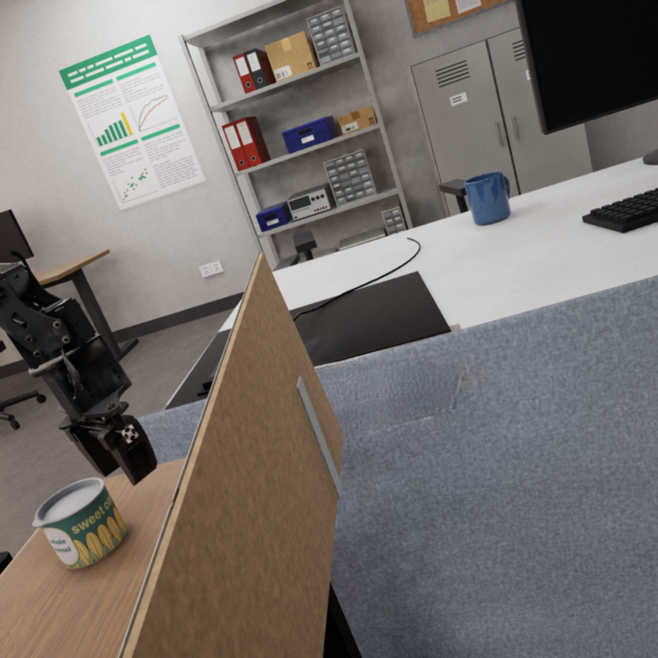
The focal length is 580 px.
Estimate the camera's range to the keyboard @ column 646, row 204.
Answer:
930 millimeters.
closest to cam between the corn can @ column 95, row 525 and the blue mug @ column 496, row 208?
Answer:
The corn can.
Determine whether point column 84, row 569 is positioned farther from the camera than point column 555, row 47.
Answer:
No.
Find which of point column 558, row 286 and point column 353, row 316 lies farther from the camera.
Answer:
Point column 353, row 316.
Tell me the distance from the camera to point column 227, row 373.
Answer:
366 millimeters.
What's the camera depth reading for point column 308, row 236?
Answer:
2048 millimeters.
Say how far the blue mug @ column 496, row 208 is from the keyboard @ column 646, row 204.
Answer:
321 millimeters.
